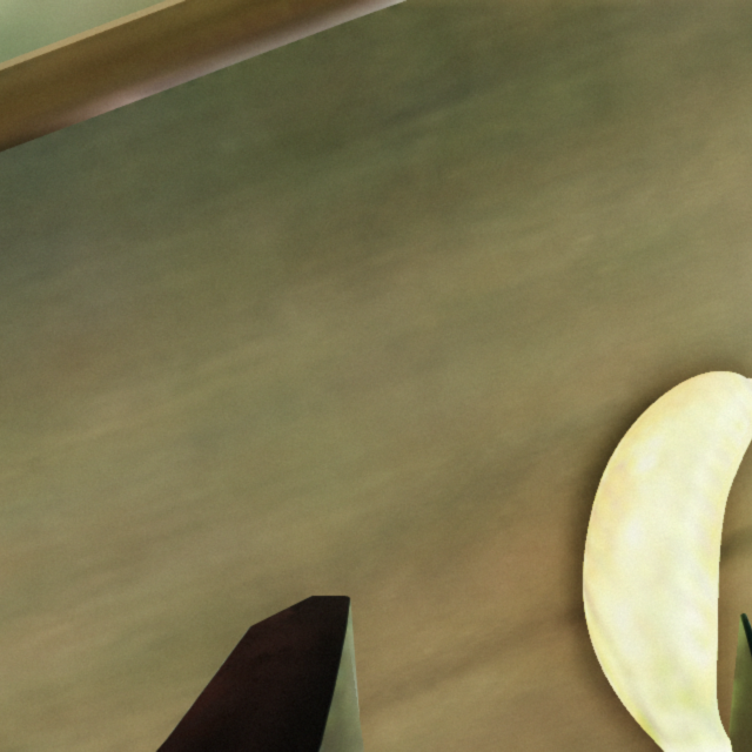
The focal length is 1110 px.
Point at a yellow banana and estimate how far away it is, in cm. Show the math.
Position in the image: (672, 696)
Endpoints: (649, 735), (686, 380)
Size in pixels = √((686 − 649)² + (735 − 380)²) = 357 px
Real size ≈ 6.3 cm
Depth = focal length × real size / size in pixels = 1110 × 6.3 / 357 = 19.6 cm
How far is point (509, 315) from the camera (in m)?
0.208
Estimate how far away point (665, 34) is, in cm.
20.7
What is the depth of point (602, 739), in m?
0.211
